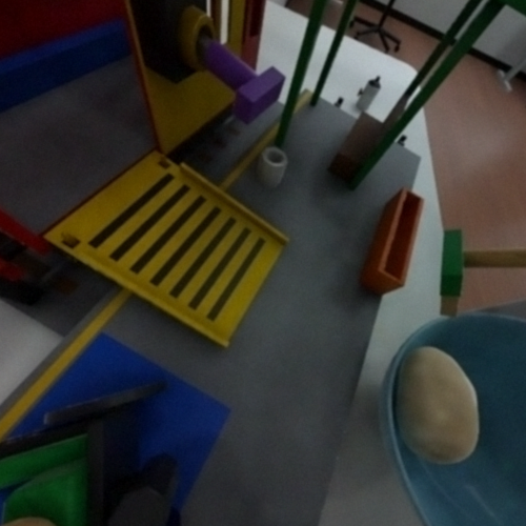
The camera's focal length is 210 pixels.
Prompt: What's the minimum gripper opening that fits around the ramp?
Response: about 12.4 centimeters

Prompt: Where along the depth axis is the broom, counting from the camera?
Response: about 10.8 centimeters

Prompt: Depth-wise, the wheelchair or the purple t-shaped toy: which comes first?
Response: the wheelchair

